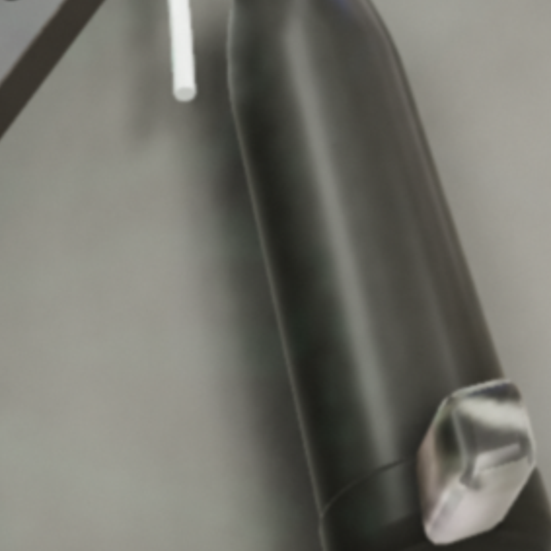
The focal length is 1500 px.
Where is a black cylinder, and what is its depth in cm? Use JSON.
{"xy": [388, 355], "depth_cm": 26.3}
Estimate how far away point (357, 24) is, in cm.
31.6
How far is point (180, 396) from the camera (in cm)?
30.1
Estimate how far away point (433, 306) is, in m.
0.270
